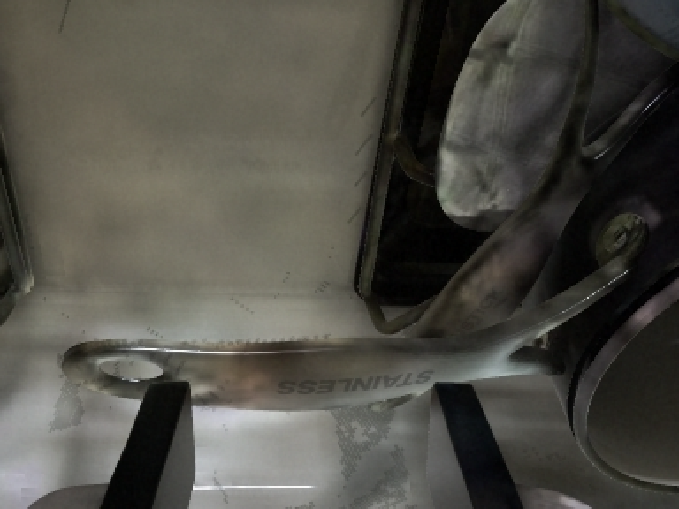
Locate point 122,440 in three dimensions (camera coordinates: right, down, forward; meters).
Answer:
(-0.119, 0.103, 0.398)

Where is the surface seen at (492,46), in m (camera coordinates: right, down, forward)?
(0.055, -0.075, 0.267)

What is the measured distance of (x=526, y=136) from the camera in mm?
291

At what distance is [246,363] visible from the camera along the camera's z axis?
0.193 meters

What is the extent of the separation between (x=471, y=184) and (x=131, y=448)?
0.224 metres

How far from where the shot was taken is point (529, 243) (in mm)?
250

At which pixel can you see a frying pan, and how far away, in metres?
(511, 260), 0.252 metres

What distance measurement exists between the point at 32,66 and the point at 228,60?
8.1 centimetres

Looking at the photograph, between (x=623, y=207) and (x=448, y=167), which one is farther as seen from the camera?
(x=448, y=167)

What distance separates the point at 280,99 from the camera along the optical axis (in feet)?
1.048

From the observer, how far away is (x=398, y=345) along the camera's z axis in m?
0.209

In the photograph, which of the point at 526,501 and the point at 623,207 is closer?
the point at 526,501

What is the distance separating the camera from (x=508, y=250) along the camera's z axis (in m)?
0.249

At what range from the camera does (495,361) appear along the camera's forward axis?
0.231m

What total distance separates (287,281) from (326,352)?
195mm

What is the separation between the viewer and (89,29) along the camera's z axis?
290 mm

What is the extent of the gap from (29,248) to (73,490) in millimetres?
285
